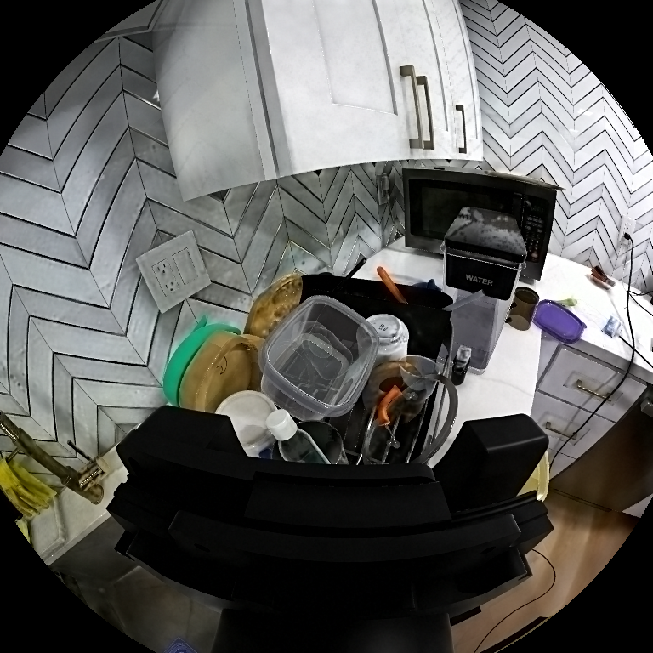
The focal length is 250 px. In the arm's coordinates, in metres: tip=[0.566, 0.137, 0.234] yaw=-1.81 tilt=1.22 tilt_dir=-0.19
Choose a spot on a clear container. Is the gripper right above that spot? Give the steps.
Clear container: pixel (321, 363)
Spot straight below the gripper: (355, 518)
Error right in the picture ≈ -0.036 m
Error up in the picture ≈ 0.178 m
Picture right, in the arm's axes = (cos(yaw), sin(yaw)) = (cos(-1.81), sin(-1.81)) = (-0.237, -0.972)
Picture up, in the arm's axes = (-sin(yaw), cos(yaw)) = (0.972, -0.237)
Move = error right * picture right + error up * picture up = -0.036 * (-0.237, -0.972) + 0.178 * (0.972, -0.237) = (0.182, -0.007) m
New position = tip + move = (0.566, 0.137) + (0.182, -0.007) = (0.748, 0.130) m
Distance to move = sqrt(0.182^2 + (-0.007)^2) = 0.182 m
Lined up (within 0.02 m)? 0.182 >= 0.02, so no
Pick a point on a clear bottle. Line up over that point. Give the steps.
Clear bottle: pixel (292, 438)
Spot straight below the gripper: (355, 518)
Error right in the picture ≈ -0.048 m
Error up in the picture ≈ 0.047 m
Picture right, in the arm's axes = (cos(yaw), sin(yaw)) = (cos(-1.81), sin(-1.81)) = (-0.237, -0.972)
Picture up, in the arm's axes = (-sin(yaw), cos(yaw)) = (0.972, -0.237)
Move = error right * picture right + error up * picture up = -0.048 * (-0.237, -0.972) + 0.047 * (0.972, -0.237) = (0.057, 0.036) m
New position = tip + move = (0.566, 0.137) + (0.057, 0.036) = (0.623, 0.173) m
Distance to move = sqrt(0.057^2 + 0.036^2) = 0.067 m
Lined up before moving (within 0.02 m)? 0.067 >= 0.02, so no
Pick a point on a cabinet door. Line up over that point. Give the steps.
Cabinet door: pixel (356, 74)
Spot straight below the gripper: (355, 518)
Error right in the picture ≈ 0.053 m
Error up in the picture ≈ 0.294 m
Picture right, in the arm's axes = (cos(yaw), sin(yaw)) = (cos(-1.81), sin(-1.81)) = (-0.237, -0.972)
Picture up, in the arm's axes = (-sin(yaw), cos(yaw)) = (0.972, -0.237)
Move = error right * picture right + error up * picture up = 0.053 * (-0.237, -0.972) + 0.294 * (0.972, -0.237) = (0.273, -0.121) m
New position = tip + move = (0.566, 0.137) + (0.273, -0.121) = (0.839, 0.016) m
Distance to move = sqrt(0.273^2 + (-0.121)^2) = 0.299 m
Lined up before moving (within 0.02 m)? 0.299 >= 0.02, so no
